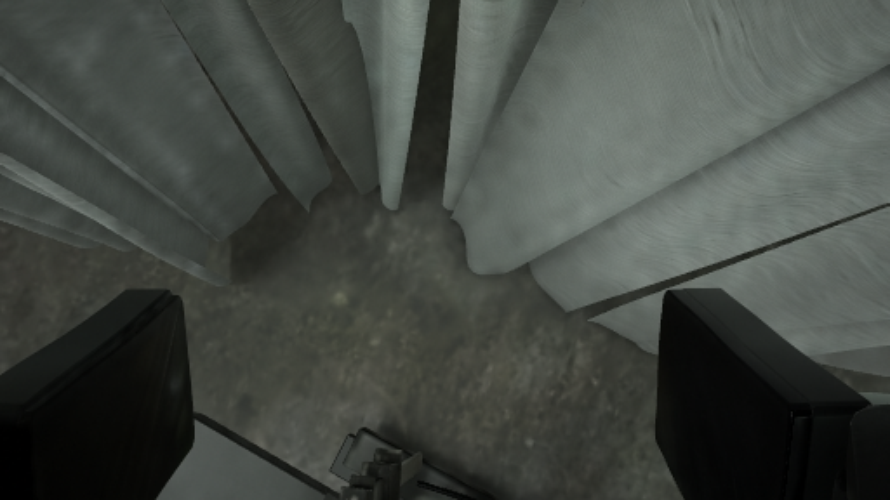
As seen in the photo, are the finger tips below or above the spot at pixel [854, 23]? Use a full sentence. The finger tips appear below the spot at pixel [854, 23] in the photo.
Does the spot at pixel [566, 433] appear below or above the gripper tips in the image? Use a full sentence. The spot at pixel [566, 433] appears below the gripper tips in the image.
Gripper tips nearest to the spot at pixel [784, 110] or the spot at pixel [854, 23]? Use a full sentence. The fingertips lie closer to one of the spot at pixel [784, 110] and the spot at pixel [854, 23]: the spot at pixel [854, 23].
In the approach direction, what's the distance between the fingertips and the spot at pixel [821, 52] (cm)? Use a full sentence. The remaining forward travel before the fingers are even with the spot at pixel [821, 52] is 23.2 centimeters.
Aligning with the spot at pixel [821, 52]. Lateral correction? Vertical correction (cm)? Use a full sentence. To center the spot at pixel [821, 52] on the tool axis, the gripper moves 16.1 centimeters right and 4.4 centimeters up.
